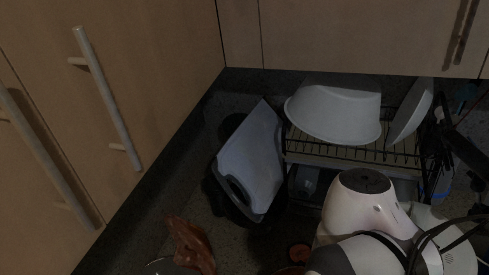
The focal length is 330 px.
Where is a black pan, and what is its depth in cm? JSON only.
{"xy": [281, 199], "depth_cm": 101.1}
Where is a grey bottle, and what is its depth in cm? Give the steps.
Location: (308, 181)
Endpoints: (295, 179), (316, 184)
Span in pixels = √((316 - 295)² + (184 - 179)²) = 22 px
Real span ≈ 6.6 cm
Distance = focal length · real span / span in pixels = 330 · 6.6 / 22 = 99.0 cm
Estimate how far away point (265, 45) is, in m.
0.729
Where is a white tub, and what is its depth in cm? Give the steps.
Location: (338, 95)
Endpoints: (284, 106), (380, 110)
Span in pixels = √((380 - 284)² + (110 - 106)²) = 96 px
Real span ≈ 27.1 cm
Distance = focal length · real span / span in pixels = 330 · 27.1 / 96 = 93.2 cm
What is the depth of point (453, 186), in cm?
115.6
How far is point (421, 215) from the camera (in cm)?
77.8
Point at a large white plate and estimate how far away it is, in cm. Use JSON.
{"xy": [416, 102], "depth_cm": 94.7}
